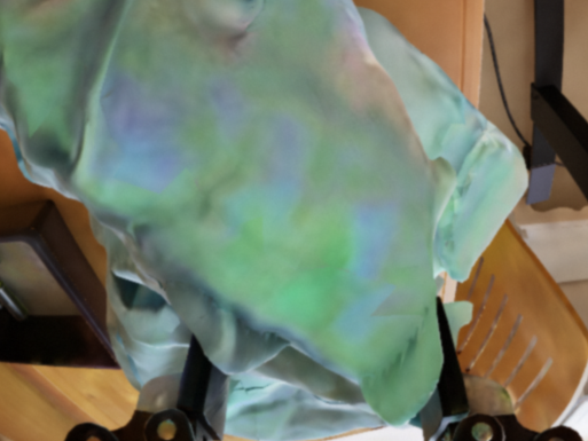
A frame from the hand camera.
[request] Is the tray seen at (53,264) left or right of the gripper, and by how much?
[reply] Left by 18.3 cm
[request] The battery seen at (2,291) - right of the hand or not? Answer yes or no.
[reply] No
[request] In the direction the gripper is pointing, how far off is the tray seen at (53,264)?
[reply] Approx. 9.8 cm
